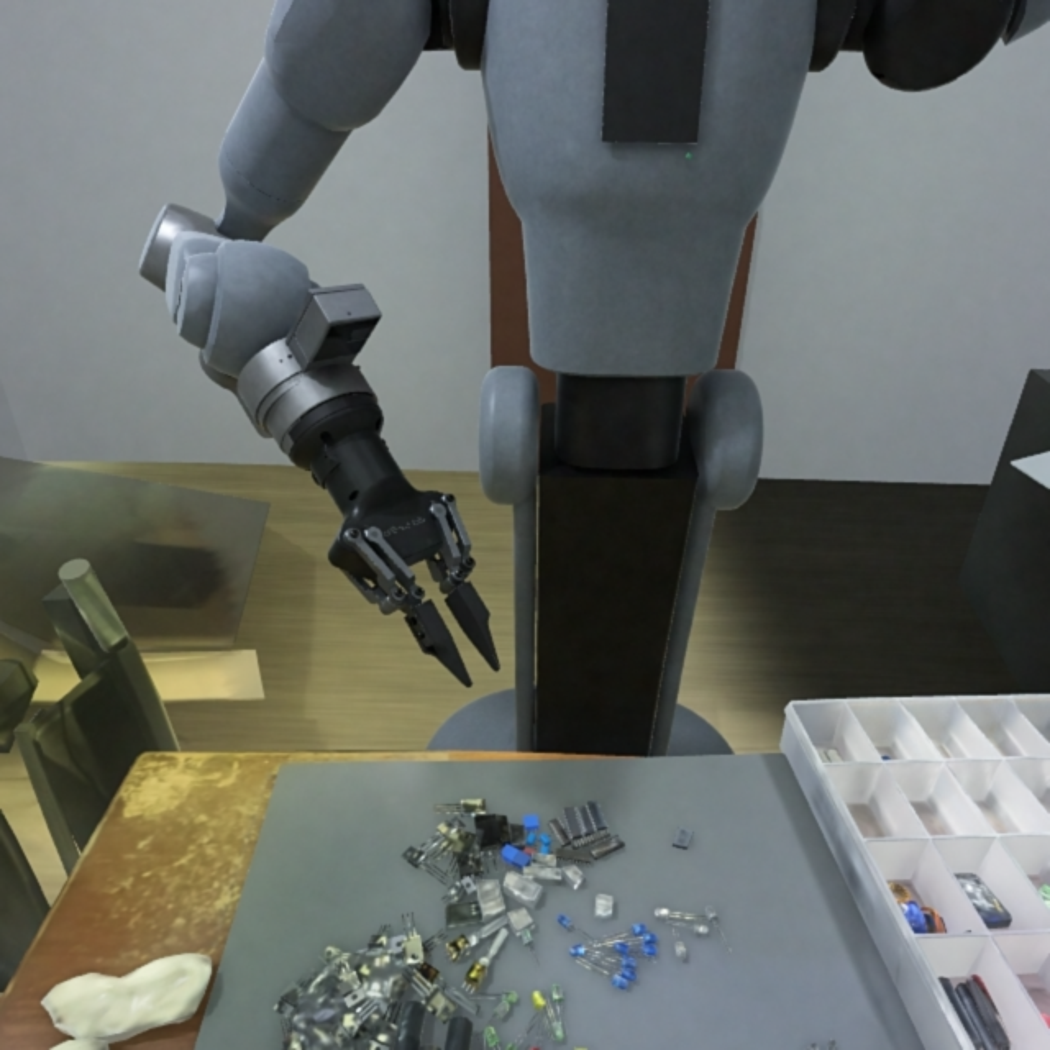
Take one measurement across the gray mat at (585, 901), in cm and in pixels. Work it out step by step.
Actual size ≈ 40.2 cm
Opposite edges: (239, 901), (854, 901)
Size in pixels = 854 - 239 = 615 px
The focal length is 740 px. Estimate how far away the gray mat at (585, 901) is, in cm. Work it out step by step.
Distance = focal length · actual size / size in pixels = 740 · 40.2 / 615 = 48.4 cm
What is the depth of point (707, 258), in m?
0.60
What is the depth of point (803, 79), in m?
0.57
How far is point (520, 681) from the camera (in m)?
0.92
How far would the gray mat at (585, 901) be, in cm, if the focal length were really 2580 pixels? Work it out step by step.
Distance = focal length · actual size / size in pixels = 2580 · 40.2 / 615 = 168.6 cm
